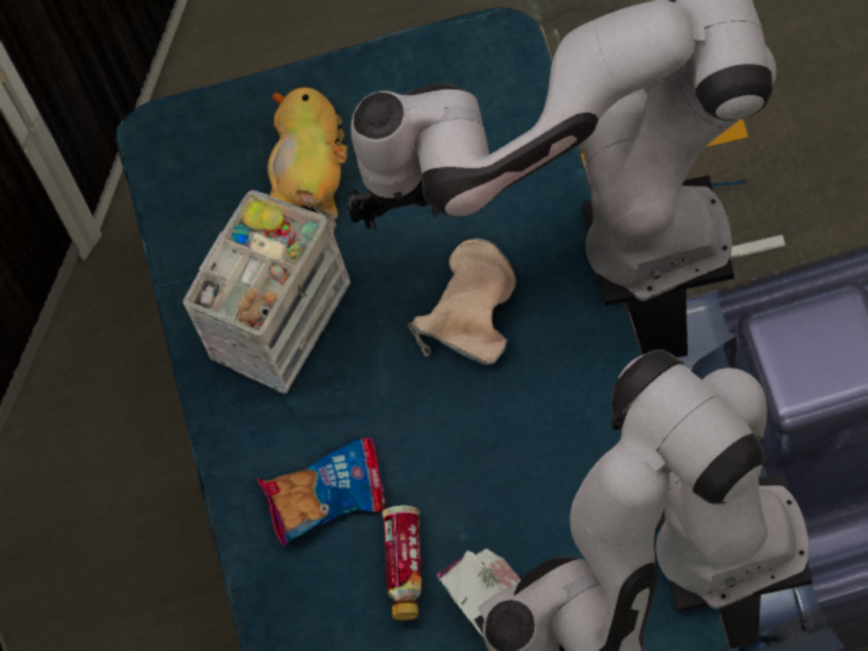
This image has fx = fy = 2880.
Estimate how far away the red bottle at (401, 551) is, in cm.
436.5
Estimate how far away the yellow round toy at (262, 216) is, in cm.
435.5
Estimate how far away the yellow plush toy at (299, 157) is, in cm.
460.8
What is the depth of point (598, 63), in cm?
380.9
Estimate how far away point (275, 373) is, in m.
4.358
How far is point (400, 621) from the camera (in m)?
4.293
